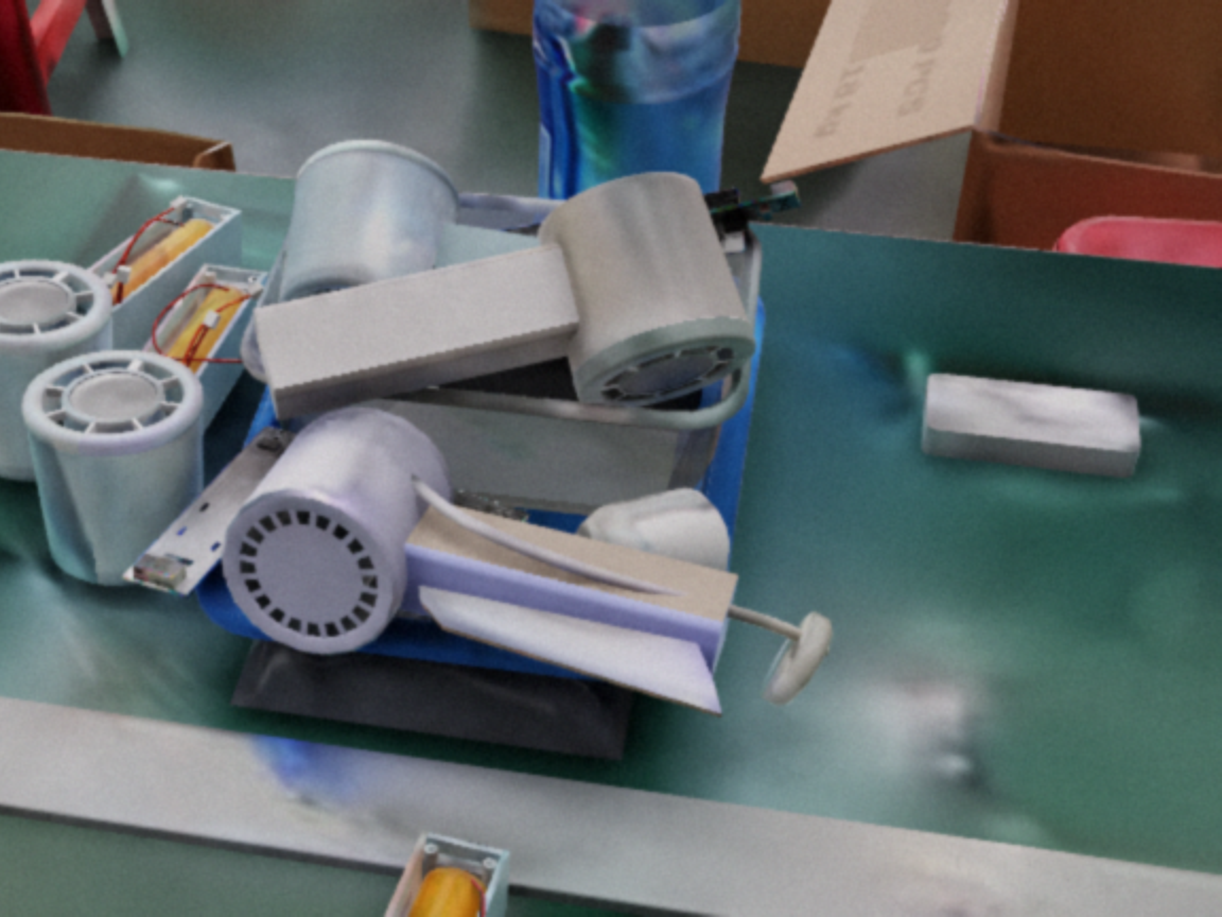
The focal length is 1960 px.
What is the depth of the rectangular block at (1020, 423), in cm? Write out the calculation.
Physical size ≈ 7.3 cm
Edges: (923, 413), (1138, 437)
Apparent size = sqrt((1138 - 923)^2 + (437 - 413)^2) = 216 px
Distance from the camera = focal length * physical size / apparent size = 1960 * 7.3 / 216 = 66.2 cm
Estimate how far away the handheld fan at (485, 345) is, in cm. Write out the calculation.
Physical size ≈ 14.7 cm
Edges: (280, 420), (725, 259)
Apparent size = sqrt((725 - 280)^2 + (420 - 259)^2) = 473 px
Distance from the camera = focal length * physical size / apparent size = 1960 * 14.7 / 473 = 60.9 cm
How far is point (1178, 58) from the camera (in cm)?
200.1
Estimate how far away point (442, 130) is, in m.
2.222
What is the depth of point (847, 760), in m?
0.592
